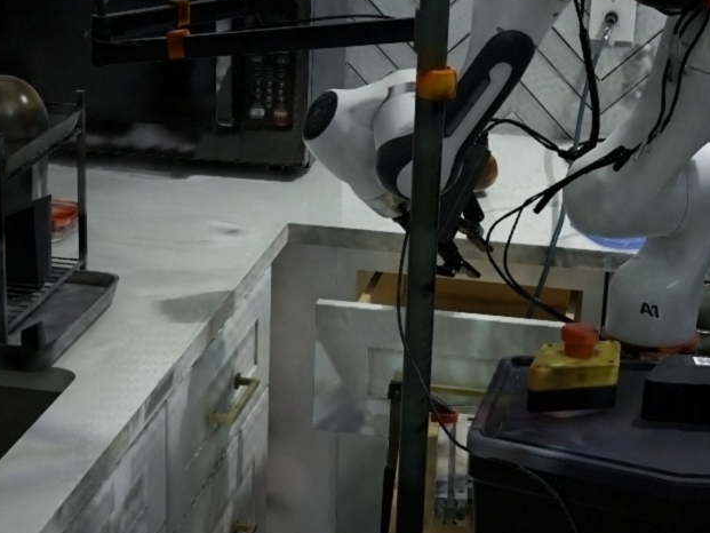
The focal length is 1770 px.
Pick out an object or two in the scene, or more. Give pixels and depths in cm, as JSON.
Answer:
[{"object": "dish rack", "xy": [29, 333], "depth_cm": 195.0}]

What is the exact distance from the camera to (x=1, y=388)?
6.685 ft

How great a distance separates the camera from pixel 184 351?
2077mm

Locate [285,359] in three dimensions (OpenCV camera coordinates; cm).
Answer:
(-10.6, 14.1, 268.8)

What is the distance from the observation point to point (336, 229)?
2572mm

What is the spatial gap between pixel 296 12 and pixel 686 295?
859 millimetres

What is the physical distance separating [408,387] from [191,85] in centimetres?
94.3

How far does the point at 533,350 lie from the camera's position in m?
2.37

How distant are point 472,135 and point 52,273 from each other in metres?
0.57

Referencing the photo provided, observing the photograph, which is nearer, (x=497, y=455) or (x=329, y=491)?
(x=497, y=455)

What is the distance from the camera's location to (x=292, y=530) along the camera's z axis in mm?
2774

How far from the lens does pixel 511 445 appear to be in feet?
5.91

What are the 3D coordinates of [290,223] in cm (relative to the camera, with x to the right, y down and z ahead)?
(-9.3, -6.2, 258.3)

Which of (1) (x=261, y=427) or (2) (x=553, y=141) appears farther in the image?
(2) (x=553, y=141)

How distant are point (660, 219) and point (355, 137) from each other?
382mm

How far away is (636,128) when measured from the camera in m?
2.06

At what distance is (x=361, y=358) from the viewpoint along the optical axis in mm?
2420

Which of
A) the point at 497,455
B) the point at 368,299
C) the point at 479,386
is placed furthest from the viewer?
the point at 368,299
